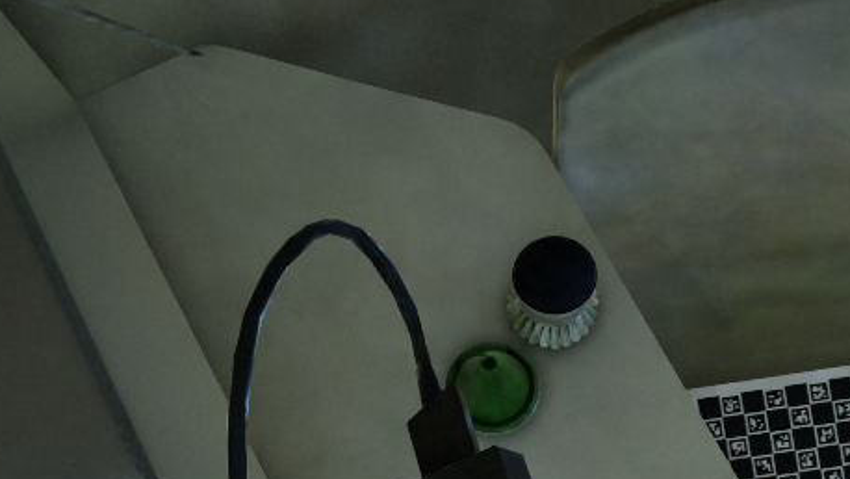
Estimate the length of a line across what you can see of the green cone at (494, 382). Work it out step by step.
Physical size: about 7.0 cm
Edges: (471, 346), (521, 424)
Apparent size = sqrt((521 - 471)^2 + (424 - 346)^2) = 93 px
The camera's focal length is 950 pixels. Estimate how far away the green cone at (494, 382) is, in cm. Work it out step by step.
Distance from the camera = focal length * physical size / apparent size = 950 * 7.0 / 93 = 71.5 cm
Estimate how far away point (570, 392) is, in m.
0.707
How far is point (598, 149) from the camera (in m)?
0.774
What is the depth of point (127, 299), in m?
0.554
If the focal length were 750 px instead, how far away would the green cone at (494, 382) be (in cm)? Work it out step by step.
Distance from the camera = focal length * physical size / apparent size = 750 * 7.0 / 93 = 56.5 cm
